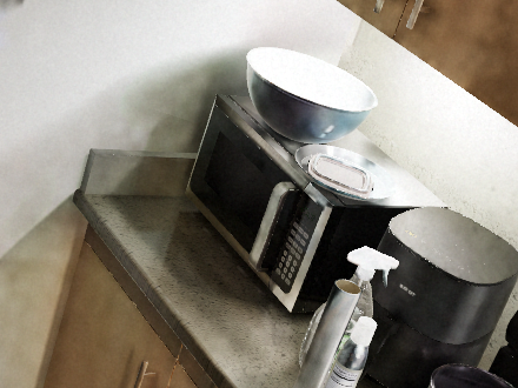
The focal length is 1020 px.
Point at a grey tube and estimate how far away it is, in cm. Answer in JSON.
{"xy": [349, 300], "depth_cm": 164.5}
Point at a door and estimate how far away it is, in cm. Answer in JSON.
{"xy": [99, 363], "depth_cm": 221.9}
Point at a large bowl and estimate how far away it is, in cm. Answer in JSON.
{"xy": [293, 78], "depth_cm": 222.9}
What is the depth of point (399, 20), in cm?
186.3
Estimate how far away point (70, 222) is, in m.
2.222
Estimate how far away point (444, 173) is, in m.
2.192
